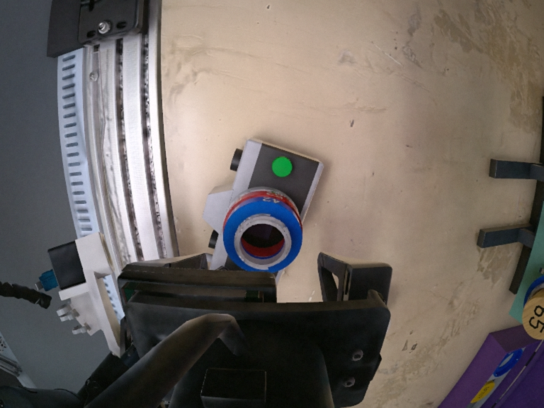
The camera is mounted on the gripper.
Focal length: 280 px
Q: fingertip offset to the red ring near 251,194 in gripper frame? left by 0.9 cm, up by 4.2 cm and forward by 3.2 cm
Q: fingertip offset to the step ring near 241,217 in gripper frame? left by 1.5 cm, up by 2.8 cm and forward by 1.5 cm
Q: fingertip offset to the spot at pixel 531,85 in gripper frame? right by 35.3 cm, up by 18.4 cm and forward by 8.4 cm
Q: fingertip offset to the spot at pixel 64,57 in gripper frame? left by 22.6 cm, up by 19.2 cm and forward by 7.6 cm
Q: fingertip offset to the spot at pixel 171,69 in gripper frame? left by 8.8 cm, up by 15.3 cm and forward by 7.9 cm
